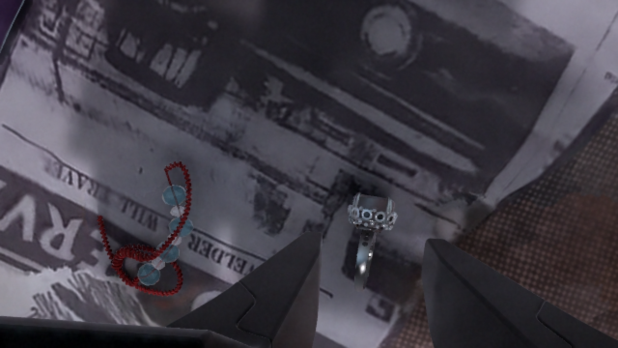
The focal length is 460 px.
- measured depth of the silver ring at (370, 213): 135 millimetres
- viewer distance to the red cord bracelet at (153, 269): 150 millimetres
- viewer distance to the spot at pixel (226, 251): 153 millimetres
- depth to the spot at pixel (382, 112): 138 millimetres
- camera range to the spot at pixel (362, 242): 134 millimetres
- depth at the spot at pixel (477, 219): 151 millimetres
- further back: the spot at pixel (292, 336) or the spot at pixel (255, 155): the spot at pixel (255, 155)
